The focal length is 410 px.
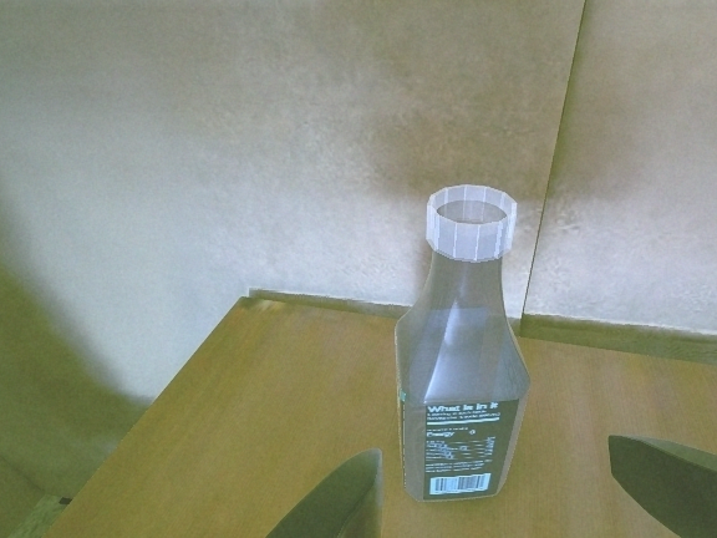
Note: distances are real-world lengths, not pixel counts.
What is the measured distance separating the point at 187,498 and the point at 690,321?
1.410 ft

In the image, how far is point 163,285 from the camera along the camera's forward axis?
0.48 meters

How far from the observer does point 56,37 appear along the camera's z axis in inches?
13.43

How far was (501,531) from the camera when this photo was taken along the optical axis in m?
0.23

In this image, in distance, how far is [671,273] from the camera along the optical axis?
32.6cm

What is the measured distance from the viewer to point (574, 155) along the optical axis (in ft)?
0.96

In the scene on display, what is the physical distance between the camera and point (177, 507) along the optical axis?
269 millimetres

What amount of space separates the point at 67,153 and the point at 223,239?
15.2 cm

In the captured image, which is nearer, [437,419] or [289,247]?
[437,419]

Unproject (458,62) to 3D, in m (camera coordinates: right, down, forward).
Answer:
(0.068, -0.139, 0.271)

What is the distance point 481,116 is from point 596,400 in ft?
0.75

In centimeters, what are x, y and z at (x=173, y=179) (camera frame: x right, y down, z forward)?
(-16.3, -8.0, 38.9)

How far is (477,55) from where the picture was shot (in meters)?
0.27

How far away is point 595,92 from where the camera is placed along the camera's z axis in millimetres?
265

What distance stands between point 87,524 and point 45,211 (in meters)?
0.32

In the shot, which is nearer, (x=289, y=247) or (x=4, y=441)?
(x=289, y=247)

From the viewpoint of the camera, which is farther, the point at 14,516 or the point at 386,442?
the point at 14,516
